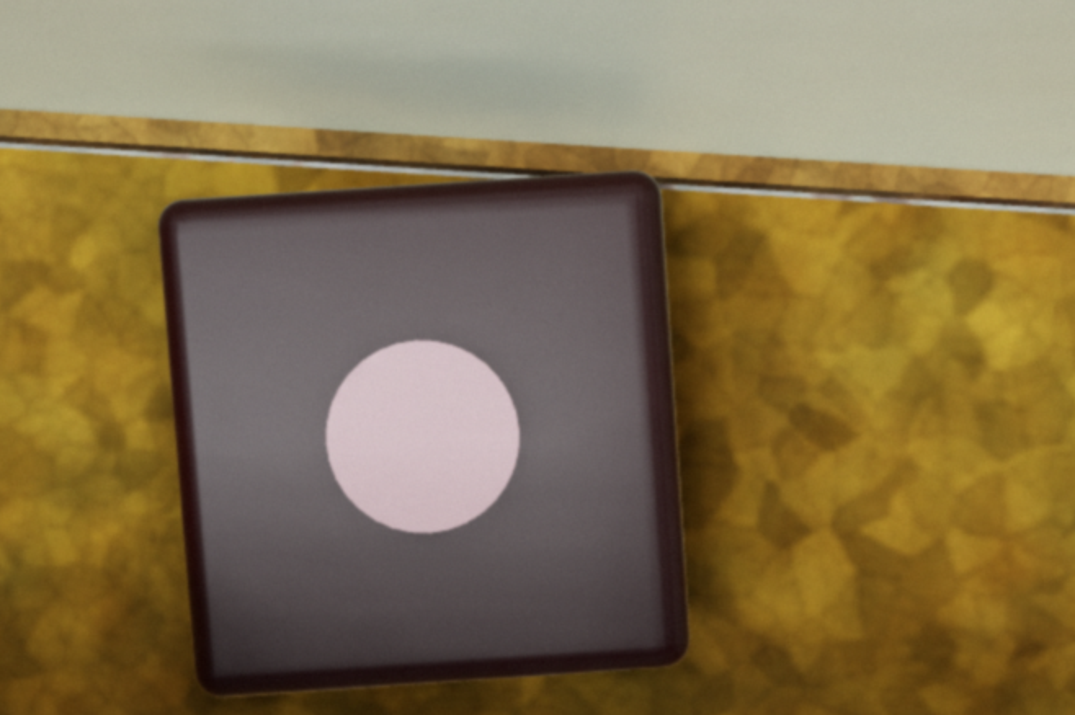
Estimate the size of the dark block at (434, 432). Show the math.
Real span ~ 3.5 cm
Endpoints: (176, 450), (676, 416)
Apparent span = sqrt((676 - 176)**2 + (450 - 416)**2) = 501 px
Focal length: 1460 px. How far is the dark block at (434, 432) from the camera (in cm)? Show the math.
Depth = focal length * real span / apparent span = 1460 * 3.5 / 501 = 10.2 cm
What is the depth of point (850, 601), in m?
0.14
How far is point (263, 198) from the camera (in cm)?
10.3
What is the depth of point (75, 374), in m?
0.14
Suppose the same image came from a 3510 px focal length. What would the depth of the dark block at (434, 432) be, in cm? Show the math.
Depth = focal length * real span / apparent span = 3510 * 3.5 / 501 = 24.5 cm
